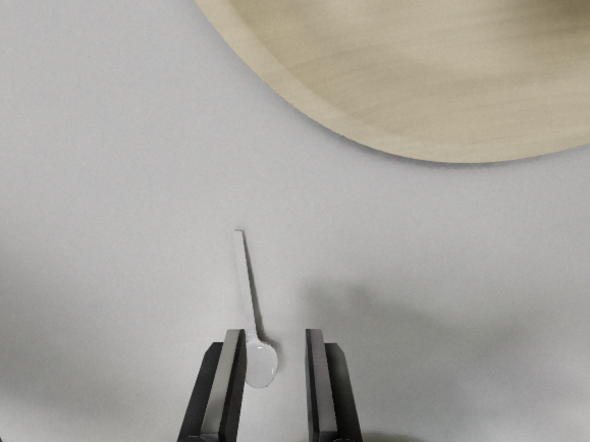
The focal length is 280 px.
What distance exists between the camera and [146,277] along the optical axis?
19.6cm

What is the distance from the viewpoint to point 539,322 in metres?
0.229

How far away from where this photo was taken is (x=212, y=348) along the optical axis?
10.4cm

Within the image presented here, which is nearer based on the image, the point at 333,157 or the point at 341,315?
the point at 333,157

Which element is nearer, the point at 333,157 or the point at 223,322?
the point at 333,157

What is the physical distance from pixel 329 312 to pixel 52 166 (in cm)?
19.6

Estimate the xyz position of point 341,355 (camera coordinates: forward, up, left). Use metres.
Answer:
(0.103, -0.048, -0.016)

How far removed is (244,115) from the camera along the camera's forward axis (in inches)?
5.20

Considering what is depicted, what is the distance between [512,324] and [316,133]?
22.3 centimetres

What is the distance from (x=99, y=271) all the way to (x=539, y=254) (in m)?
0.290

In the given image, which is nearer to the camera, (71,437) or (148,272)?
(148,272)

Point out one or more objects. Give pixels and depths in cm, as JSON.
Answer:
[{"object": "white spoon", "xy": [262, 357], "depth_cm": 25.0}]

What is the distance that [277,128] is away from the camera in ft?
0.446

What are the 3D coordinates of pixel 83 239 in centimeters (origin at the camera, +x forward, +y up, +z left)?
(17.5, -1.1, 13.3)

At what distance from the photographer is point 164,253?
18.3 cm

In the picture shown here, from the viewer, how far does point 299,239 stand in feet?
0.581

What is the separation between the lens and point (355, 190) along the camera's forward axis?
157mm

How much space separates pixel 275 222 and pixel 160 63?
0.315ft
